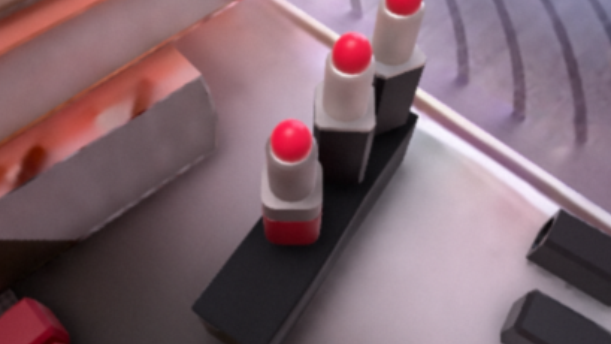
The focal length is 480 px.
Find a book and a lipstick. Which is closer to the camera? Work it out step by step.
Book: pixel (171, 108), depth ≈ 20.1 cm
Lipstick: pixel (332, 108), depth ≈ 15.5 cm
Compare the depths: 15.5 < 20.1
Closer to the camera: lipstick
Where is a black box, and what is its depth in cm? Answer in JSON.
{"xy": [272, 277], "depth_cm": 17.2}
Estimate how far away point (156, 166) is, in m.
0.221
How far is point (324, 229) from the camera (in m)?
0.182
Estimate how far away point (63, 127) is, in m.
0.184
